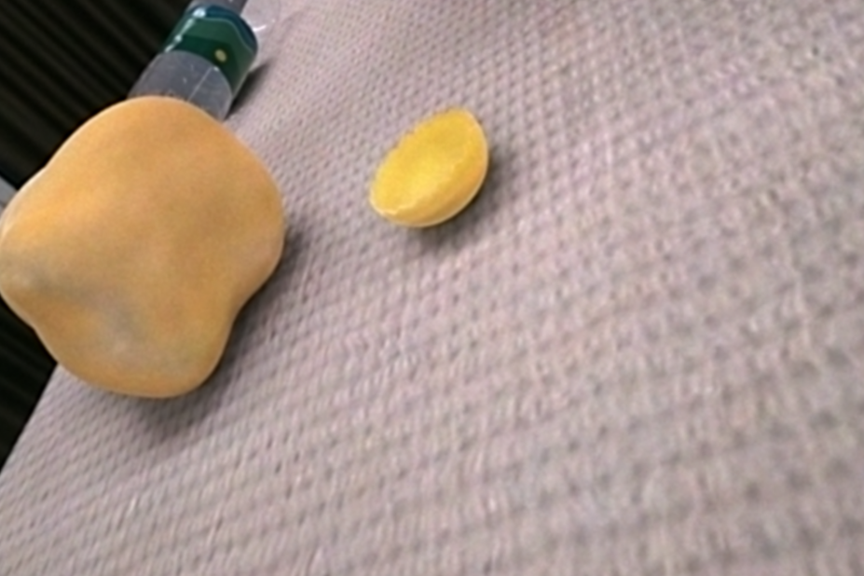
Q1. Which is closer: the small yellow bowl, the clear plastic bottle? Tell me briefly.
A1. Pretty sure it's the small yellow bowl.

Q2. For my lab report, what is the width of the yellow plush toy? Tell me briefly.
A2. Around 111 mm, I'd say.

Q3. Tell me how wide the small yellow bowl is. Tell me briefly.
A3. Roughly 45 mm.

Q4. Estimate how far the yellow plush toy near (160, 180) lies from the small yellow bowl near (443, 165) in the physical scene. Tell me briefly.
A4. Around 108 mm.

